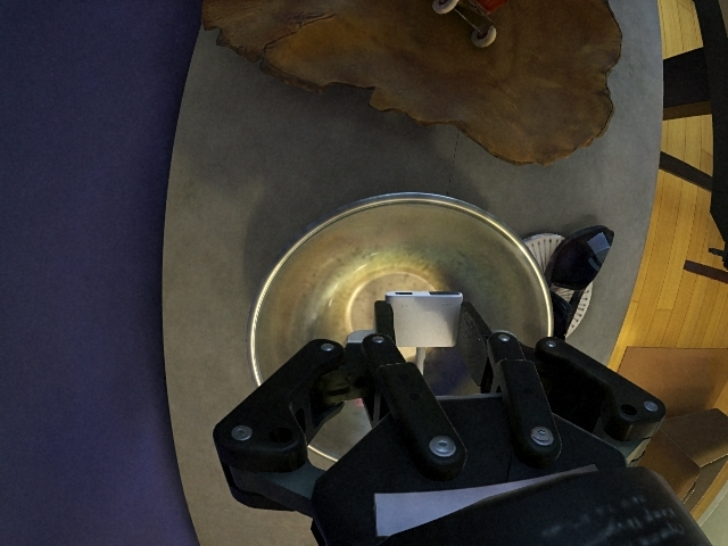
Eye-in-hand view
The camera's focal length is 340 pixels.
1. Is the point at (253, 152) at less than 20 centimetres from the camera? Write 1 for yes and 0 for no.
0
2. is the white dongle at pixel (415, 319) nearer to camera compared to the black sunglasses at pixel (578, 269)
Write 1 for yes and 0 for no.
1
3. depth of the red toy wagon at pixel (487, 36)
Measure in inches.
Approximately 7.8 inches
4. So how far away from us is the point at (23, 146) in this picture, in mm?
Approximately 100 millimetres
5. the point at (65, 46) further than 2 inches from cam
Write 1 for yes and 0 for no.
1
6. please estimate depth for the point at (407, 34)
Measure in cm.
Approximately 20.8 centimetres
